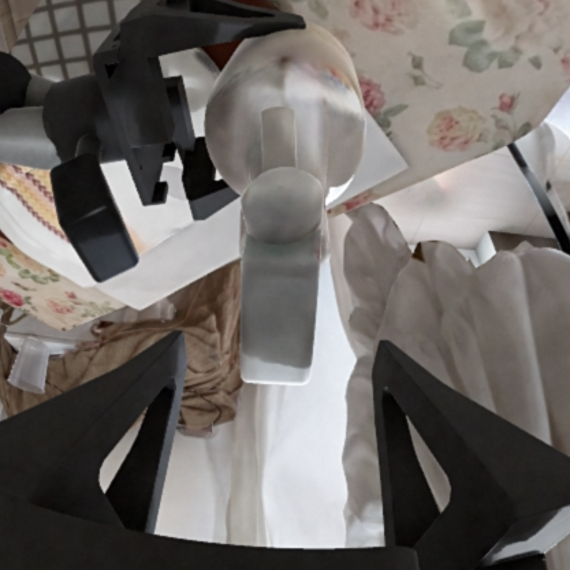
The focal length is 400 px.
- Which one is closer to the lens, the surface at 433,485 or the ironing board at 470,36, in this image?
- The ironing board at 470,36 is closest.
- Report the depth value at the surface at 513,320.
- Somewhere near 334 mm.
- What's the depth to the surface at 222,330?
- About 1028 mm.
